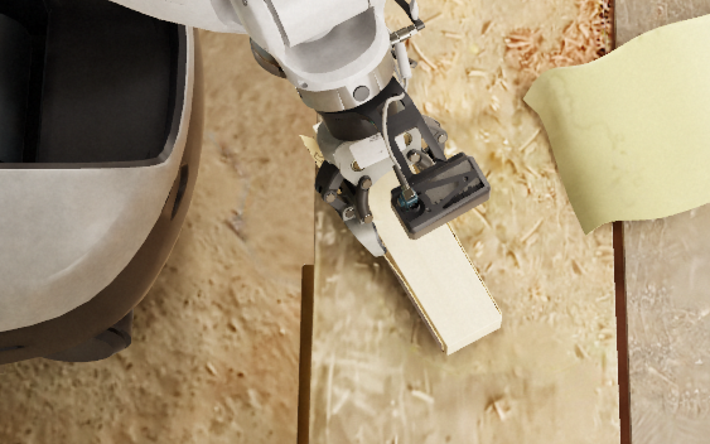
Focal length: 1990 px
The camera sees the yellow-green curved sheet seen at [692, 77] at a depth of 1.61 m.
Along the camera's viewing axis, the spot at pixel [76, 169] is 2.06 m out.
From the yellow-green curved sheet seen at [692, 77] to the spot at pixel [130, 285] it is 0.77 m.
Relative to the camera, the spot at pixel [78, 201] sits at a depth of 2.05 m.
